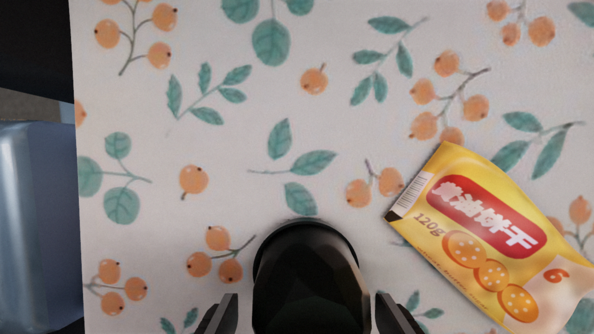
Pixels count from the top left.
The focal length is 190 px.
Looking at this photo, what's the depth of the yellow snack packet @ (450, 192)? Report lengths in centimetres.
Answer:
Its depth is about 14.1 cm.
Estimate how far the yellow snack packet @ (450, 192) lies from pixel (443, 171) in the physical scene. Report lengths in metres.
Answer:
I get 0.017 m.
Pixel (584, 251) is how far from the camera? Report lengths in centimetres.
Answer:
The depth is 16.0 cm.
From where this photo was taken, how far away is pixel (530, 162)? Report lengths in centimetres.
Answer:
15.5 cm.
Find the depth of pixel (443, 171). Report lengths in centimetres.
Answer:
Approximately 14.1 cm.
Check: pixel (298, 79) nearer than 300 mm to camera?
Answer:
yes
